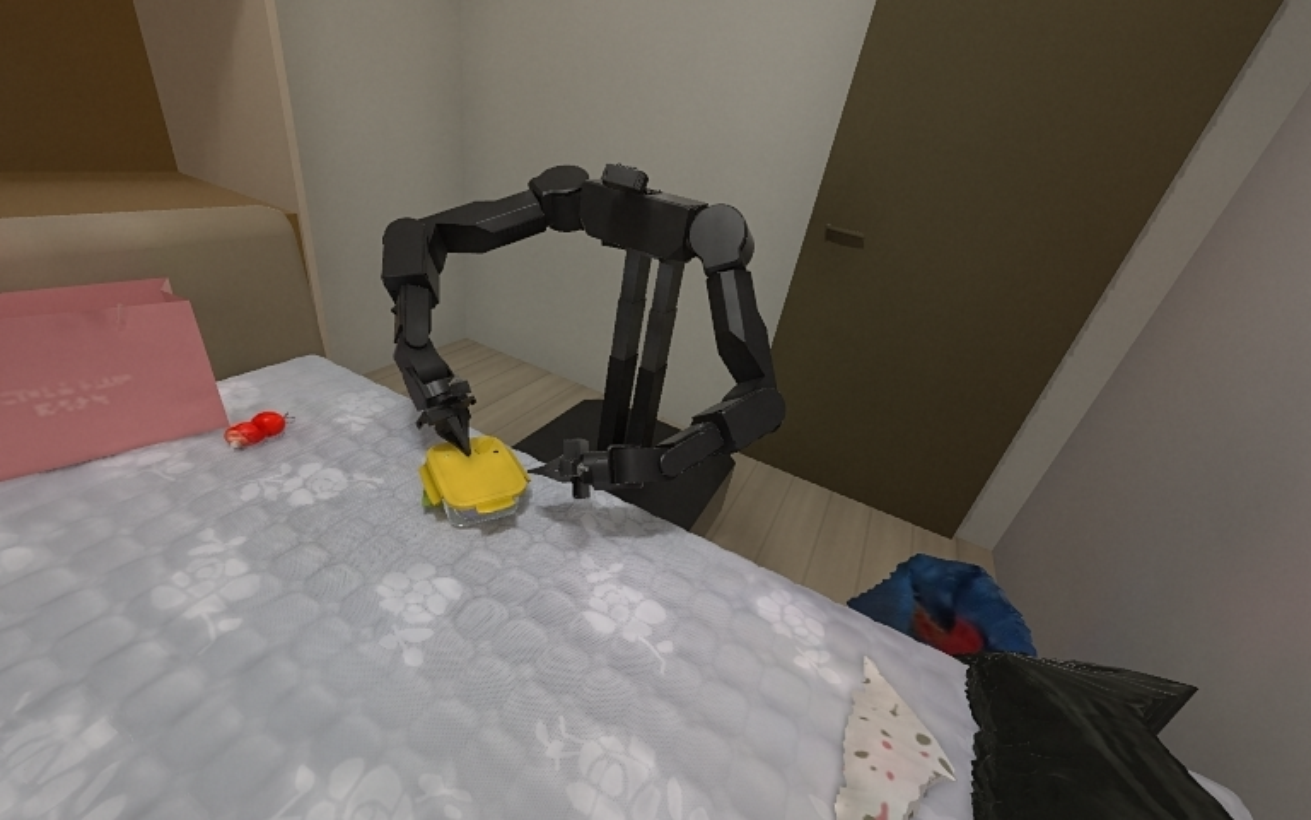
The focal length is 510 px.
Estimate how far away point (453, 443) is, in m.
0.972
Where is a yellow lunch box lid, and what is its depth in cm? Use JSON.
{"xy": [507, 477], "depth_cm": 94.1}
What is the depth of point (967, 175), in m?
1.508
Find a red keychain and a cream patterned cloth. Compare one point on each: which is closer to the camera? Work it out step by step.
Red keychain: pixel (246, 429), depth ≈ 97.0 cm
Cream patterned cloth: pixel (890, 737), depth ≈ 68.3 cm
Comparison: 68.3 < 97.0
Answer: cream patterned cloth
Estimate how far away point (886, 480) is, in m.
1.972
